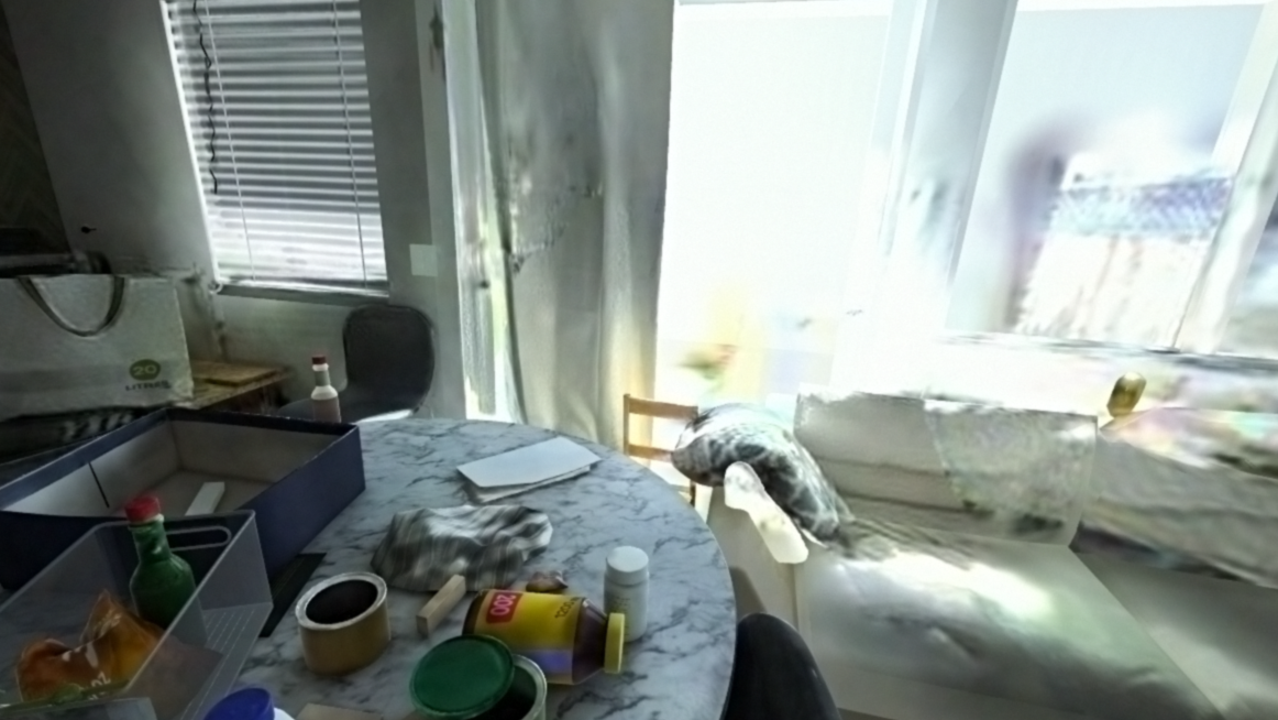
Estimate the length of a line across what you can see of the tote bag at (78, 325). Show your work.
Physical size ≈ 46.3 cm
Edges: (75, 274), (84, 415)
Size in pixels = √((84 - 75)² + (415 - 274)²) = 141 px
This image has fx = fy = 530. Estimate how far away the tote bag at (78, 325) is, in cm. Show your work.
Depth = focal length × physical size / size in pixels = 530 × 46.3 / 141 = 174.0 cm
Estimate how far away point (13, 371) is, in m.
1.650
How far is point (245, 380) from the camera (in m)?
2.162
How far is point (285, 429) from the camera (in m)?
0.861
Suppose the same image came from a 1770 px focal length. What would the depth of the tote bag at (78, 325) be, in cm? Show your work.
Depth = focal length × physical size / size in pixels = 1770 × 46.3 / 141 = 581.2 cm
